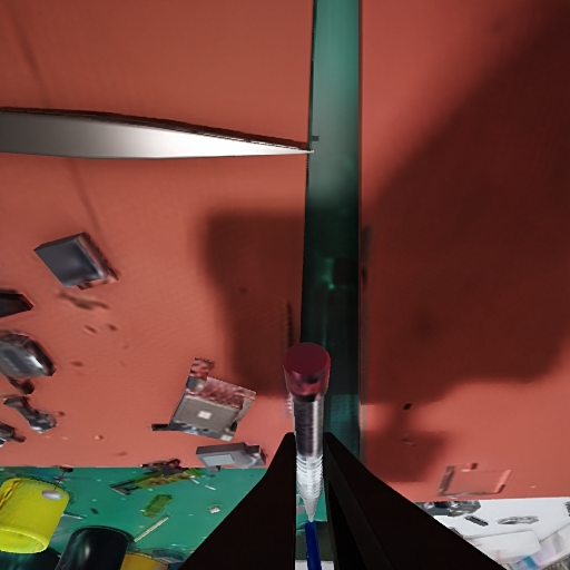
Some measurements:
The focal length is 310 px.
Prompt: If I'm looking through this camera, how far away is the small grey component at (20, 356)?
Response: The camera is 11.1cm from the small grey component at (20, 356).

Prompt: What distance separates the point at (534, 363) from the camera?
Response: Depth: 11.5cm.

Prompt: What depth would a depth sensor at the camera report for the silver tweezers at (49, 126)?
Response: The silver tweezers at (49, 126) sits about 6.7cm away.

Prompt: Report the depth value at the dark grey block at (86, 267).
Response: About 8.9cm from the camera.

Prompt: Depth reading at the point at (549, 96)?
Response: The depth is 6.7cm.

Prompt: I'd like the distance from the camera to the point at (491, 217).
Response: 8.3cm.

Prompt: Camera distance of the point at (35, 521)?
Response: The point at (35, 521) sits about 17.3cm away.

